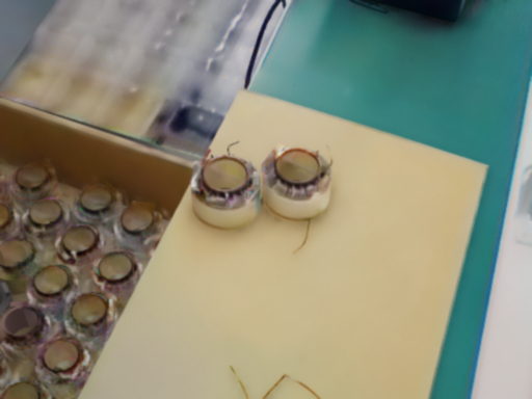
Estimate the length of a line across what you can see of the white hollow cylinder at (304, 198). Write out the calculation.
Actual size ~ 5.5 cm
Edges: (261, 197), (329, 200)
Size in pixels = sqrt((329 - 261)**2 + (200 - 197)**2) = 68 px
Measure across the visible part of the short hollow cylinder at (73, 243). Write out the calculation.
Actual size ~ 5.6 cm
Edges: (56, 232), (97, 259)
Size in pixels = sqrt((97 - 56)**2 + (259 - 232)**2) = 49 px
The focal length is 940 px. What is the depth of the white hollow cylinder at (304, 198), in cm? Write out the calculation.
Distance from the camera = focal length * actual size / size in pixels = 940 * 5.5 / 68 = 76.0 cm
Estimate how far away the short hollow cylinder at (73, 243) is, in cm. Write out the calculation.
Distance from the camera = focal length * actual size / size in pixels = 940 * 5.6 / 49 = 107.4 cm
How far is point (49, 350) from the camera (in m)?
0.945
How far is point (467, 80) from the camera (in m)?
0.868
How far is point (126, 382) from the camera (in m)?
0.667
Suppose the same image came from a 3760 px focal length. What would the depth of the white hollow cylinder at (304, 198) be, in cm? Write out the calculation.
Distance from the camera = focal length * actual size / size in pixels = 3760 * 5.5 / 68 = 304.1 cm
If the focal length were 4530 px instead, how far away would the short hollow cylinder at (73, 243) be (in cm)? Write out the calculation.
Distance from the camera = focal length * actual size / size in pixels = 4530 * 5.6 / 49 = 517.7 cm
